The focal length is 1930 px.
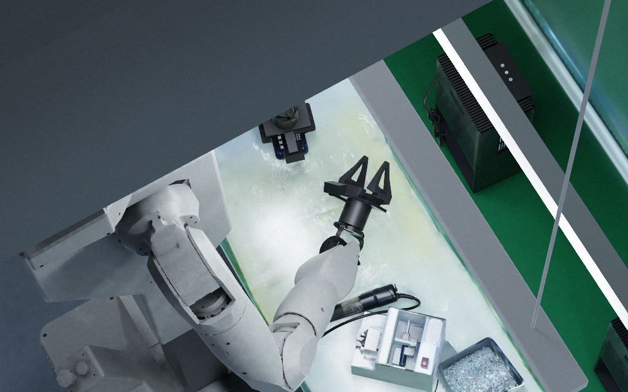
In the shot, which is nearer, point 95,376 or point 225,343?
point 225,343

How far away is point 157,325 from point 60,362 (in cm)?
59.3

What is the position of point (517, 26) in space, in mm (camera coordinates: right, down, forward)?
(468, -390, 4440)

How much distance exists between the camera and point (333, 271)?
156.58 inches

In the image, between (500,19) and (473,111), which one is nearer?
(473,111)

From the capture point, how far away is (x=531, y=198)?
4.291 meters

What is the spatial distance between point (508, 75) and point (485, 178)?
0.312 m

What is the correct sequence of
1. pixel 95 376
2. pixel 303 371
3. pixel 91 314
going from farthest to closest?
pixel 91 314 → pixel 95 376 → pixel 303 371

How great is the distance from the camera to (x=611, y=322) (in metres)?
3.823

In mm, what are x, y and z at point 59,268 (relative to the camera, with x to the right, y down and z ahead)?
(-455, 130, 3442)

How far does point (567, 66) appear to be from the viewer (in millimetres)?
4400

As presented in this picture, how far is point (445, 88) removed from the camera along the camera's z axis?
408.4cm

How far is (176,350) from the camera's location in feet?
14.123

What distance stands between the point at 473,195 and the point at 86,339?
3.225ft

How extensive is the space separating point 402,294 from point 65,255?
1.077 metres

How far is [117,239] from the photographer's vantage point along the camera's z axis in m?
3.470

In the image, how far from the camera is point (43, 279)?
3447 mm
